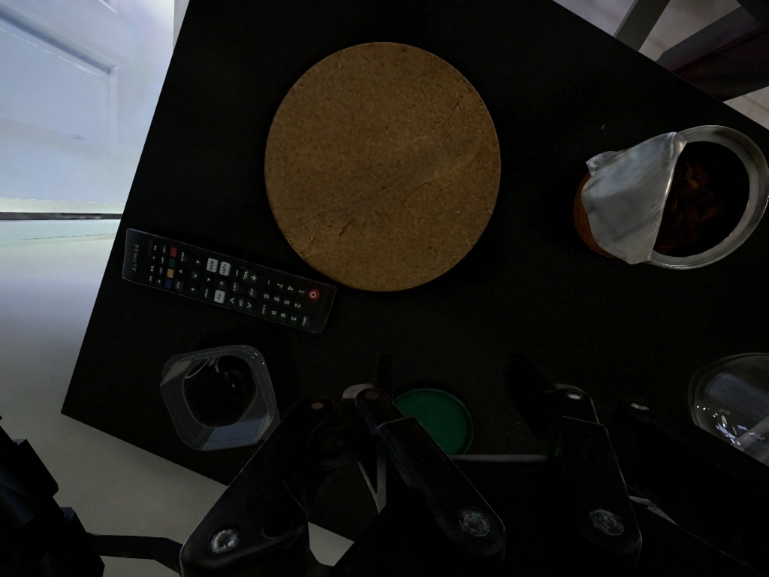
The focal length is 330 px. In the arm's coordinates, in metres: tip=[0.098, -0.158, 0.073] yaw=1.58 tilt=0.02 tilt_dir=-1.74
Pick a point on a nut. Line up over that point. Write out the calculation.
Nut: at (686, 188)
Where the gripper would land: (425, 304)
Offset right in the picture: about 0.170 m
Offset up in the picture: about 0.091 m
Picture right, in the arm's axes = (cos(yaw), sin(yaw)) = (cos(1.58), sin(1.58)) = (-0.009, 1.000)
Picture up, in the arm's axes = (-sin(yaw), cos(yaw)) = (-1.000, -0.009)
Move = offset right * picture right + offset up * picture up = 0.170 * (-0.009, 1.000) + 0.091 * (-1.000, -0.009) = (-0.093, 0.169) m
Goal = tip + move = (0.098, -0.158) + (-0.093, 0.169) = (0.005, 0.011) m
Length of the move = sqrt((-0.093)^2 + 0.169^2) = 0.193 m
Already lined up (within 0.02 m)? 0.193 >= 0.02, so no
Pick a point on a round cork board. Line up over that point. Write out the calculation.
Round cork board: at (361, 121)
Where the gripper would land: (425, 304)
Offset right in the picture: about -0.051 m
Offset up in the picture: about 0.144 m
Picture right, in the arm's axes = (cos(yaw), sin(yaw)) = (cos(1.58), sin(1.58)) = (-0.009, 1.000)
Picture up, in the arm's axes = (-sin(yaw), cos(yaw)) = (-1.000, -0.009)
Move = offset right * picture right + offset up * picture up = -0.051 * (-0.009, 1.000) + 0.144 * (-1.000, -0.009) = (-0.144, -0.052) m
Goal = tip + move = (0.098, -0.158) + (-0.144, -0.052) = (-0.046, -0.210) m
Length of the move = sqrt((-0.144)^2 + (-0.052)^2) = 0.153 m
Already lined up (within 0.02 m)? 0.153 >= 0.02, so no
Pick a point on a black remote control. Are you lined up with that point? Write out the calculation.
Black remote control: at (283, 293)
Where the gripper would land: (425, 304)
Offset right in the picture: about -0.117 m
Offset up in the picture: about 0.015 m
Picture right, in the arm's axes = (cos(yaw), sin(yaw)) = (cos(1.58), sin(1.58)) = (-0.009, 1.000)
Picture up, in the arm's axes = (-sin(yaw), cos(yaw)) = (-1.000, -0.009)
Move = offset right * picture right + offset up * picture up = -0.117 * (-0.009, 1.000) + 0.015 * (-1.000, -0.009) = (-0.014, -0.117) m
Goal = tip + move = (0.098, -0.158) + (-0.014, -0.117) = (0.084, -0.275) m
Length of the move = sqrt((-0.014)^2 + (-0.117)^2) = 0.118 m
Lined up (within 0.02 m)? 0.118 >= 0.02, so no
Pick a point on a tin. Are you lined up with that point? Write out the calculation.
Tin: at (635, 180)
Where the gripper would land: (425, 304)
Offset right in the picture: about 0.116 m
Offset up in the picture: about 0.094 m
Picture right, in the arm's axes = (cos(yaw), sin(yaw)) = (cos(1.58), sin(1.58)) = (-0.009, 1.000)
Picture up, in the arm's axes = (-sin(yaw), cos(yaw)) = (-1.000, -0.009)
Move = offset right * picture right + offset up * picture up = 0.116 * (-0.009, 1.000) + 0.094 * (-1.000, -0.009) = (-0.095, 0.115) m
Goal = tip + move = (0.098, -0.158) + (-0.095, 0.115) = (0.003, -0.043) m
Length of the move = sqrt((-0.095)^2 + 0.115^2) = 0.149 m
Lined up (within 0.02 m)? 0.149 >= 0.02, so no
